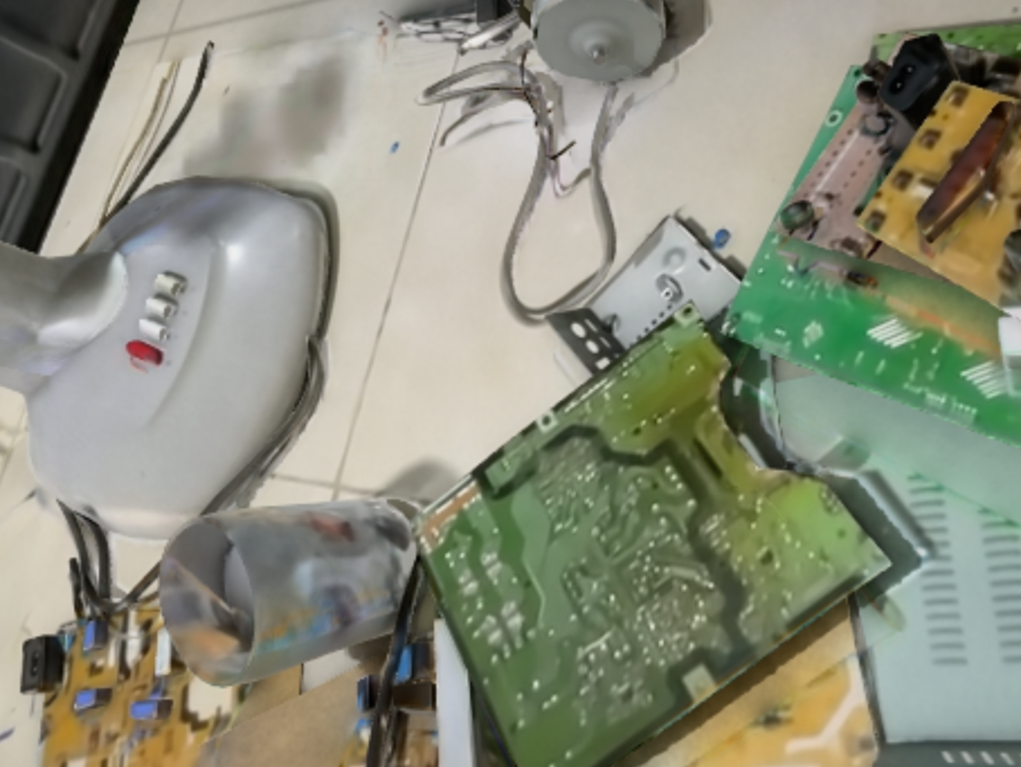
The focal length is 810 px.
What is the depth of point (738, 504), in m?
0.426
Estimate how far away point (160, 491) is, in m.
0.652
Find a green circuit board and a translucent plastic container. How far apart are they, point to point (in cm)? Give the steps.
Green circuit board: at (606, 513), depth: about 45.5 cm
Translucent plastic container: at (264, 581), depth: about 44.4 cm
Offset across the image: about 19.0 cm
Depth offset = 45.5 - 44.4 = 1.1 cm
Distance = sqrt(offset across the image^2 + depth offset^2) = sqrt(19.0^2 + 1.1^2) = 19.0 cm
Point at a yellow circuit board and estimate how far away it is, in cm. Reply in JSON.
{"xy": [1013, 219], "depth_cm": 35.9}
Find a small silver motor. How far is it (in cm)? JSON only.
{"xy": [574, 21], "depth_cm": 53.8}
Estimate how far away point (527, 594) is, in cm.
46.0
